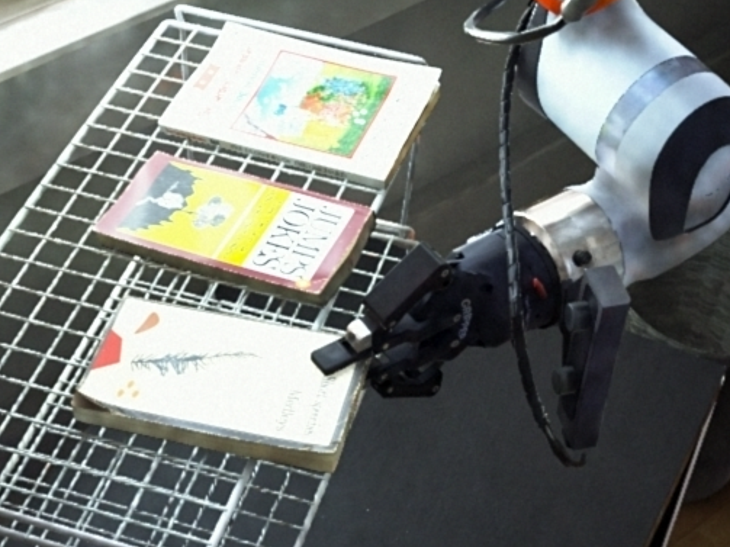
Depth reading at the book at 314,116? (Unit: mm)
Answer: 1115 mm
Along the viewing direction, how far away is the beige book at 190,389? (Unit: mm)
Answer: 909 mm
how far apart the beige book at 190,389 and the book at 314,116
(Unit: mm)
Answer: 316 mm
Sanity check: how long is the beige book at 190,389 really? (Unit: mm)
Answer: 179 mm
